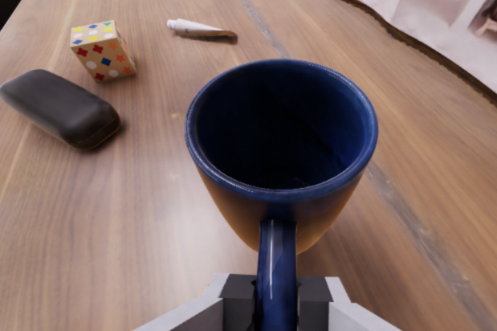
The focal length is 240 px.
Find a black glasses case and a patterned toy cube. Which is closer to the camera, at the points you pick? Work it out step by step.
Black glasses case: at (75, 109), depth ≈ 25.8 cm
Patterned toy cube: at (102, 64), depth ≈ 33.1 cm
Compare the depths: 25.8 < 33.1
Closer to the camera: black glasses case
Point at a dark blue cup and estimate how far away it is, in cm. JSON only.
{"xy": [290, 123], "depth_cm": 15.5}
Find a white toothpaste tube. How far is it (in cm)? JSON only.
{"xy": [190, 30], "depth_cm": 40.8}
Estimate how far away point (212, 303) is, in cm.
6.3
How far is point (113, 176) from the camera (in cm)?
25.2
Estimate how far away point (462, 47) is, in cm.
32.9
